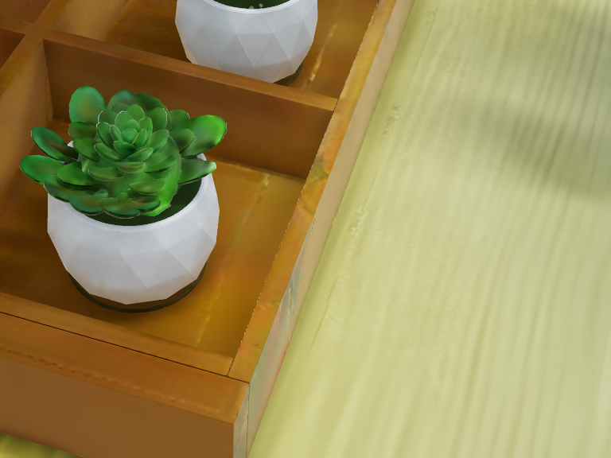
In this image, the depth of the succulent at (x=140, y=157) is roughly 359mm.
From the lens, the spot at (x=242, y=62) is about 457mm away.
The offset in depth of the spot at (x=315, y=260) relative to the spot at (x=68, y=384) is 81mm.
